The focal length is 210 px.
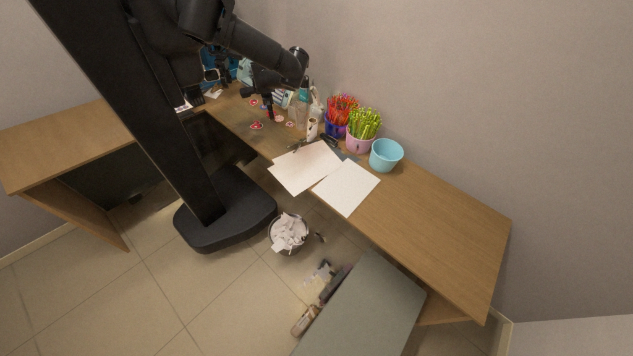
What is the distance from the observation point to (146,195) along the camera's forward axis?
5.731ft

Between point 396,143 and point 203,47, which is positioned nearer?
point 396,143

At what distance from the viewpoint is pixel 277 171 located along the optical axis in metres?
1.028

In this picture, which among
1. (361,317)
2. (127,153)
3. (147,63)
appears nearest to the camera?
(147,63)

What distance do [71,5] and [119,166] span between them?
1374mm

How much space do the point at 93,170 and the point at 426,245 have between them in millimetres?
2052

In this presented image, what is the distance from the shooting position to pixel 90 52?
0.556 meters

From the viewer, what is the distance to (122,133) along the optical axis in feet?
3.614

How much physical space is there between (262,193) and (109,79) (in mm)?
1042

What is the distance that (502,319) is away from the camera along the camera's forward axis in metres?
1.394

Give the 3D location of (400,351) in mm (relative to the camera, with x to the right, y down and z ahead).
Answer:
(378, 778, 944)

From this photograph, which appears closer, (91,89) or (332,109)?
(332,109)

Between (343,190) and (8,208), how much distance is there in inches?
76.05

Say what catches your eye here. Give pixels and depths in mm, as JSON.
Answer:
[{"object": "white paper sheet", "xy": [301, 178], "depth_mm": 1016}, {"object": "pale blue bucket", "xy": [387, 151], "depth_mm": 1135}, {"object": "tall clear cup", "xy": [302, 109], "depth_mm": 1204}]

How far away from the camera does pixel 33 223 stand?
1.350 m

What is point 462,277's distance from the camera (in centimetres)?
80.4

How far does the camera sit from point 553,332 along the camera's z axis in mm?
1107

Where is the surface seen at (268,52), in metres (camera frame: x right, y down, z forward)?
(-0.143, -0.373, 0.627)
